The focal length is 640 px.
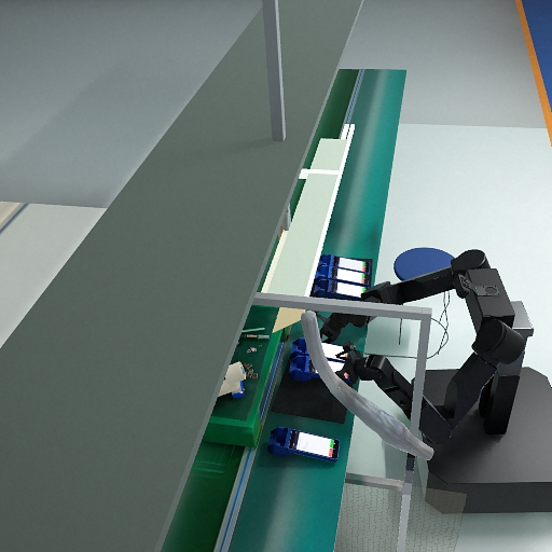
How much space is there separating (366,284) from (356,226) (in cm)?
47.4

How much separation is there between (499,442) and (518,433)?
0.094m

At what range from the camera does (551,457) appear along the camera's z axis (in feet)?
8.395

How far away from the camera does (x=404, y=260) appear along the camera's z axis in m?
3.262

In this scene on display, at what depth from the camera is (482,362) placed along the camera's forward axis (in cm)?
213.8

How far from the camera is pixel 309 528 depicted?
1.891 metres

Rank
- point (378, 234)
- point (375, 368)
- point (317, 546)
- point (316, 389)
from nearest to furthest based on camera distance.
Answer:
point (317, 546), point (375, 368), point (316, 389), point (378, 234)

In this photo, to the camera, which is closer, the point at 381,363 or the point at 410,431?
the point at 410,431

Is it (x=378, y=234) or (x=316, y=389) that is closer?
(x=316, y=389)

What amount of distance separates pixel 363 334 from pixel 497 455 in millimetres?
736

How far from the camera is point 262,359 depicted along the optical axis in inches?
90.60

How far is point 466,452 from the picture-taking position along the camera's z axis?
102.50 inches

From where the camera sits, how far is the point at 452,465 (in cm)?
256.0

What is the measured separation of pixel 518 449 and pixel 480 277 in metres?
0.775

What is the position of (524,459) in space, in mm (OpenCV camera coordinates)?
(989, 731, 2559)

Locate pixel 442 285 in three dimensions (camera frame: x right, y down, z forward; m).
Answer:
(0.643, 0.035, 2.482)

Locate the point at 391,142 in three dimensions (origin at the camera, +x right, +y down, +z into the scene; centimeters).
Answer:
(67.9, -78.0, 376.9)

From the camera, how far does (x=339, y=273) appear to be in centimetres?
275.3

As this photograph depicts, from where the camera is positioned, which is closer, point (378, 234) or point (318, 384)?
point (318, 384)

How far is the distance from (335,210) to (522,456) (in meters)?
1.417

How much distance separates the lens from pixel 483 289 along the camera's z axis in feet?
7.509

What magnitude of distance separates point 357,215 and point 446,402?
122.2 cm

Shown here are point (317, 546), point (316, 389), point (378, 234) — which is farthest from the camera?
point (378, 234)
